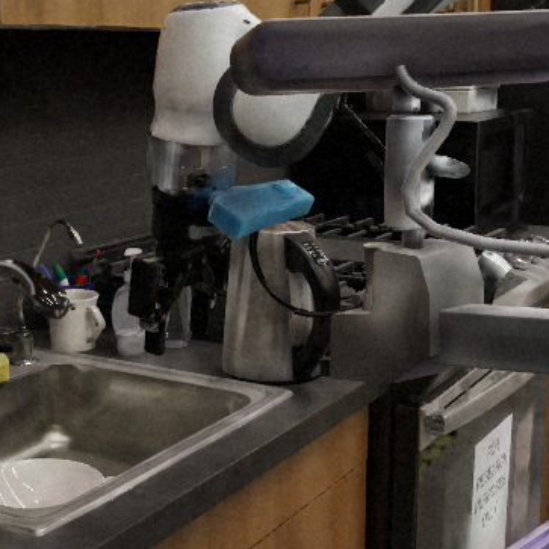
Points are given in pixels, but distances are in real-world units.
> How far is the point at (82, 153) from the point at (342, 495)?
77 cm.
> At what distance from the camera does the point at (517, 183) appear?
285 cm.
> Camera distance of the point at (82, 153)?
199 cm.
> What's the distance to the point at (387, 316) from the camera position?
55 cm.
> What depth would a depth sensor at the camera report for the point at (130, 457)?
166 cm.
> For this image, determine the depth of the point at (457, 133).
247 cm.
